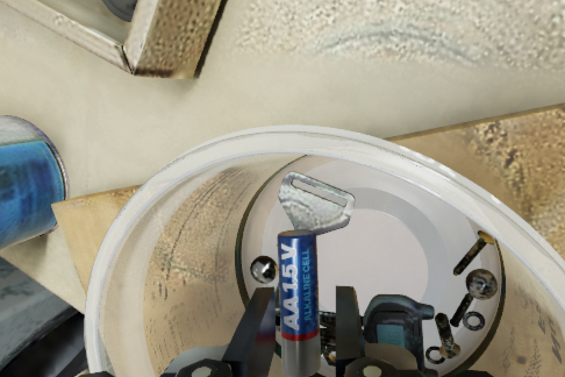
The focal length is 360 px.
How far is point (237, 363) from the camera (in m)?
0.081
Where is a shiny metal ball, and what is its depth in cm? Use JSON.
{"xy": [259, 265], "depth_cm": 14.4}
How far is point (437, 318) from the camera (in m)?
0.130
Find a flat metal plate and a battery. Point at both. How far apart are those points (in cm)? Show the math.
Flat metal plate: at (294, 200), depth ~ 13.6 cm
Battery: at (298, 256), depth ~ 12.3 cm
Gap across the image ~ 1.8 cm
Depth gap = 13.6 - 12.3 = 1.3 cm
Total distance = sqrt(gap across the image**2 + depth gap**2) = sqrt(1.8**2 + 1.3**2) = 2.2 cm
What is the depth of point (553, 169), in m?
0.118
